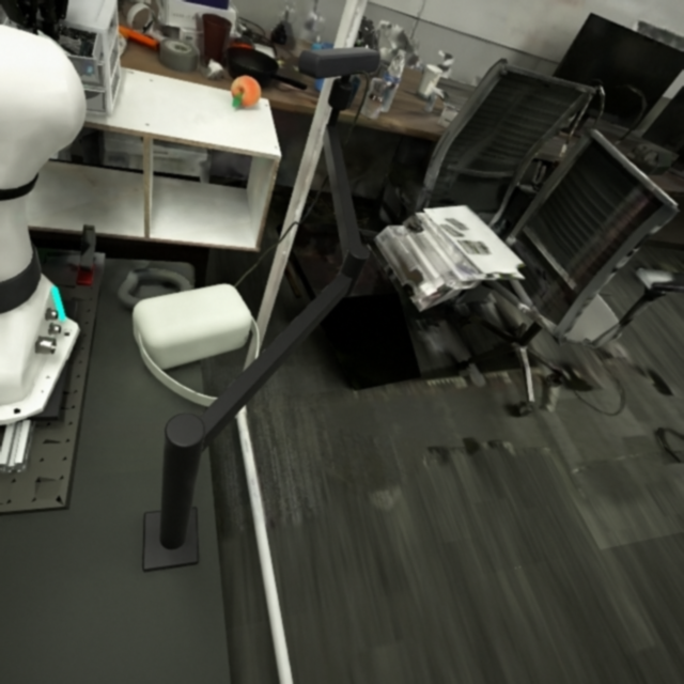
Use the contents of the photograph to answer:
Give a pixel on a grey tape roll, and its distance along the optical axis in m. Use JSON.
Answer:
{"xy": [183, 58], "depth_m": 1.410}

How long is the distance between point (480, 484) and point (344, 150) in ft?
5.75

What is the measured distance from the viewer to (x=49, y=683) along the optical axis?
0.47 m

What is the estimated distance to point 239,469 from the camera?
1.49m

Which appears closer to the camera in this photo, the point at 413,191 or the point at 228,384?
the point at 228,384

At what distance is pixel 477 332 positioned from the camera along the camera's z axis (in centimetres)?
231.1

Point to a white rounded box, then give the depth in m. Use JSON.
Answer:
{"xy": [169, 338], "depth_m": 0.676}

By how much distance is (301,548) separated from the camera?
1396mm

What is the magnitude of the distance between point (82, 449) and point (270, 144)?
33.72 inches

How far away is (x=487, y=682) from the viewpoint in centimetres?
132.0

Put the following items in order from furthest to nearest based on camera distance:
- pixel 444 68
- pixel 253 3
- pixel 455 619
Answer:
pixel 444 68 → pixel 253 3 → pixel 455 619

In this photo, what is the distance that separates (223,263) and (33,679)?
1758 mm

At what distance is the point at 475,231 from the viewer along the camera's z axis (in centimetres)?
166.6

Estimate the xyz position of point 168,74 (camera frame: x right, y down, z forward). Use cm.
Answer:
(-52.2, -80.5, 139.9)

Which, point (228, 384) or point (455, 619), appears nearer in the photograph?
point (455, 619)

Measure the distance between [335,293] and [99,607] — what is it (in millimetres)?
450

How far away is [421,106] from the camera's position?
188.7cm

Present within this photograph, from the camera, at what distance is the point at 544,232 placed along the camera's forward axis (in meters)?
1.71

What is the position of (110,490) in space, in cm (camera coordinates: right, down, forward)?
(-30.0, 19.2, 60.3)
